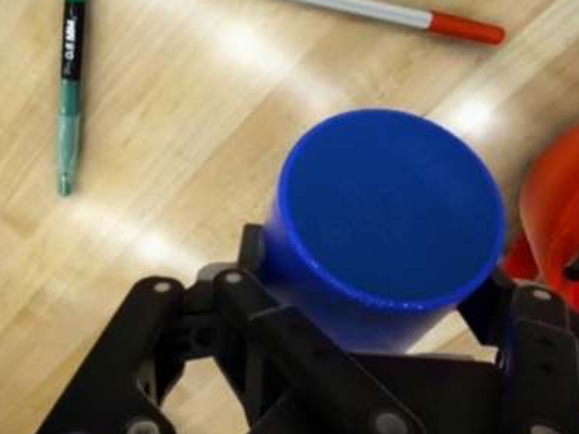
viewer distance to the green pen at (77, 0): 21cm.
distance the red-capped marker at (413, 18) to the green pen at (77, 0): 18cm.
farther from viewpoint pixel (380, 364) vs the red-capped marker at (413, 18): The red-capped marker at (413, 18).
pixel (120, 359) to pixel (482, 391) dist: 7cm.
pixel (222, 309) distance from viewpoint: 11cm.
